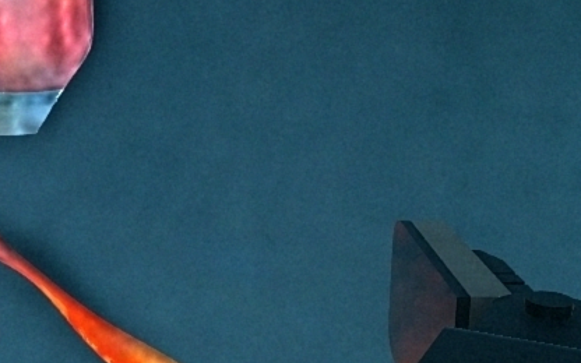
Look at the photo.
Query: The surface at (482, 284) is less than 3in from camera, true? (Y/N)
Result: N
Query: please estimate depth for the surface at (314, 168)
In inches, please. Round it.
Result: Roughly 10in
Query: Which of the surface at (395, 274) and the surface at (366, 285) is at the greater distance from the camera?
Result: The surface at (366, 285)
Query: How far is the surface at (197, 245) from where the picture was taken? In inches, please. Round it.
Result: Roughly 10in
